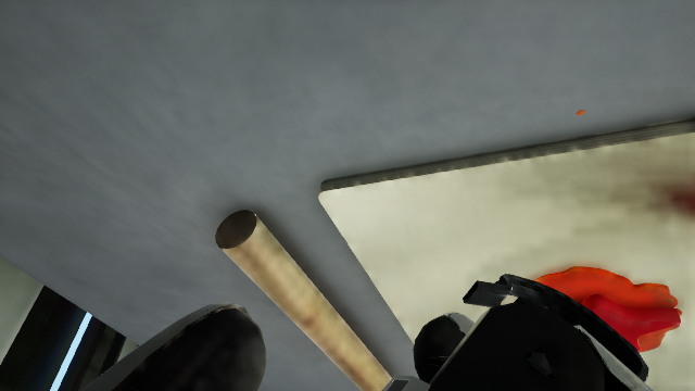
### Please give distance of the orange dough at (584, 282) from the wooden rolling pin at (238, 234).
The orange dough at (584, 282) and the wooden rolling pin at (238, 234) are 0.189 metres apart.

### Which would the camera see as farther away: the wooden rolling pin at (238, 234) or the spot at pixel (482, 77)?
In this photo, of the wooden rolling pin at (238, 234) and the spot at pixel (482, 77), the more distant one is the wooden rolling pin at (238, 234).

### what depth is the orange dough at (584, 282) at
The range from the camera to the orange dough at (584, 282) is 0.278 metres.

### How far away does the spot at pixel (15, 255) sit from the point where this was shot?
The z-distance from the camera to the spot at pixel (15, 255) is 0.369 metres.

